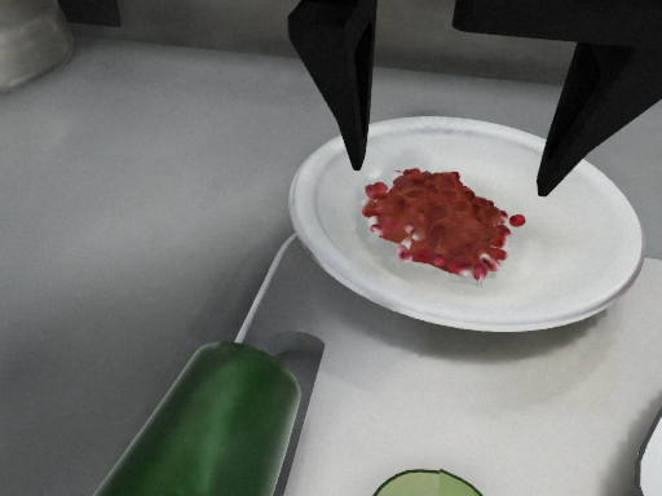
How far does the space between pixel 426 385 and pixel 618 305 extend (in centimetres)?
9.4

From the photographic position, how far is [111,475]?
0.377 feet

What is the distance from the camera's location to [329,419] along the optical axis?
6.41 inches

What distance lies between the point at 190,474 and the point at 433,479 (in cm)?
6.5

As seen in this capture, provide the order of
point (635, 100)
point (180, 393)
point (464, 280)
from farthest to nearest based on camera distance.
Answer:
point (464, 280)
point (635, 100)
point (180, 393)

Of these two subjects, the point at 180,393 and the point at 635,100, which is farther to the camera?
the point at 635,100

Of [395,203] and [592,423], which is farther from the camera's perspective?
[395,203]

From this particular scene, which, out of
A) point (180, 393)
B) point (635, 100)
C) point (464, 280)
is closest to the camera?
point (180, 393)

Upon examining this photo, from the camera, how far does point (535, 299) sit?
7.17 inches

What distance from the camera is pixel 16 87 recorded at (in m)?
0.379

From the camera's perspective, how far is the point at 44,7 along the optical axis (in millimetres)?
386

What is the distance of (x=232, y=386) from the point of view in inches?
5.10

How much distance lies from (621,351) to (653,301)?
0.036 meters

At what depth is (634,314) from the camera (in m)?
0.198

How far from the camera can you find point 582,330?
0.630ft

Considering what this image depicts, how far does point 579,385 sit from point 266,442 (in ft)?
0.378

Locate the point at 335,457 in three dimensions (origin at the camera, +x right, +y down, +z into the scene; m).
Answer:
(0.001, 0.066, 0.153)

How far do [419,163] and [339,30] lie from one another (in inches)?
4.64

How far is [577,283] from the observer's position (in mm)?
184

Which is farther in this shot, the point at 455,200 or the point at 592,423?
the point at 455,200

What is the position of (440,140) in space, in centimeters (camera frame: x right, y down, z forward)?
(6.0, -5.9, 26.6)

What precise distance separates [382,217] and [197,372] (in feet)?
0.396

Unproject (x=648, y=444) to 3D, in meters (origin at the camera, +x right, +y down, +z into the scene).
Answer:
(0.088, 0.055, 0.135)
